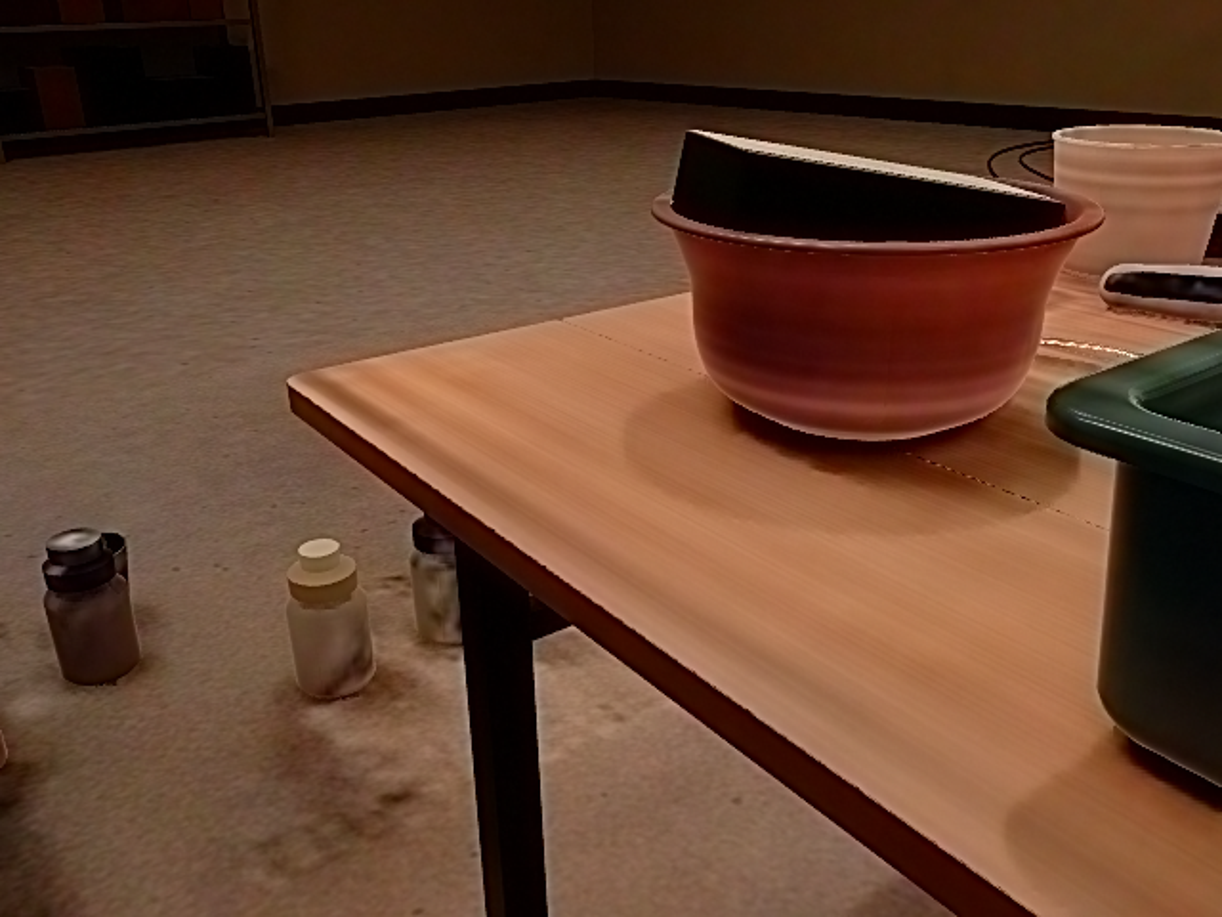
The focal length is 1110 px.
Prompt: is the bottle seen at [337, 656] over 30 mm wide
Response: yes

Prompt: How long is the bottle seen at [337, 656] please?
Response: roughly 149 mm

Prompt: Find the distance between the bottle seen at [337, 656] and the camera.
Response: roughly 1017 mm

